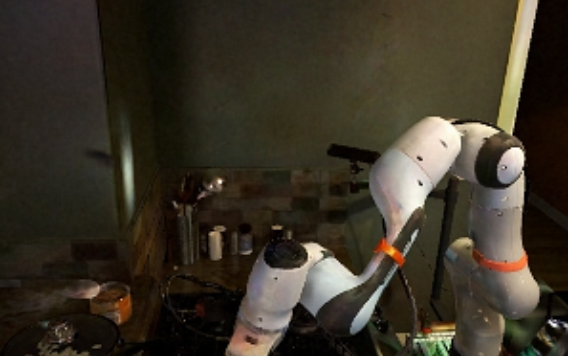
Question: In terms of distance to the camera, which is greater: the can lid located at <81, 288> or the surface at <404, 190>?
Answer: The more distant is the can lid located at <81, 288>.

Question: Give me the depth of the surface at <410, 2>. Report lengths in m.
Answer: Looks like 1.617 m.

Question: Is the camera more than 3 m away from the surface at <85, 272>?
Answer: No

